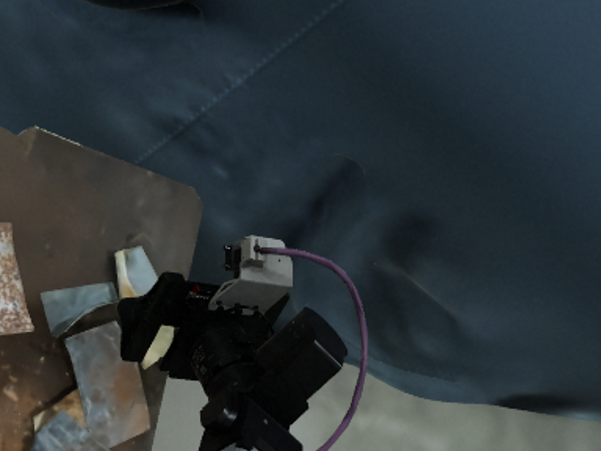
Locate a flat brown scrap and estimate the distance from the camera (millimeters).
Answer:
[75,409], 1783 millimeters

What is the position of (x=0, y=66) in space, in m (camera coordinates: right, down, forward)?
(-0.328, -0.174, 2.086)

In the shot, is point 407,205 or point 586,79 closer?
point 586,79

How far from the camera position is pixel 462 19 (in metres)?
1.742

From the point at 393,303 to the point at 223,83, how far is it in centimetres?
35.8

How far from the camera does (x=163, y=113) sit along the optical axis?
1.989 metres

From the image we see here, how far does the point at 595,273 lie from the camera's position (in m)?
1.927

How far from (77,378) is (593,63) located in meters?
0.562

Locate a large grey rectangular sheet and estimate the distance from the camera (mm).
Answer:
(100, 390), 1799 mm

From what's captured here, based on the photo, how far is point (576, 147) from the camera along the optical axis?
5.947 feet

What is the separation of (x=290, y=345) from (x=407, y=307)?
0.481 metres

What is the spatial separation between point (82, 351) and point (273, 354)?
223 millimetres

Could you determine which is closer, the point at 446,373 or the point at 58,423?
the point at 58,423

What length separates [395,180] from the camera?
1.910 m

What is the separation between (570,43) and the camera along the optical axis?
5.756 feet

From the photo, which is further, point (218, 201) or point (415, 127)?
point (218, 201)

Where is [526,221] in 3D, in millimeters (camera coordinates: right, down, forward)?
(224, -4, 1894)

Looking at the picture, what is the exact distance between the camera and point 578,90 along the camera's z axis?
177.8 cm

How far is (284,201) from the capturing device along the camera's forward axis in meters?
2.016
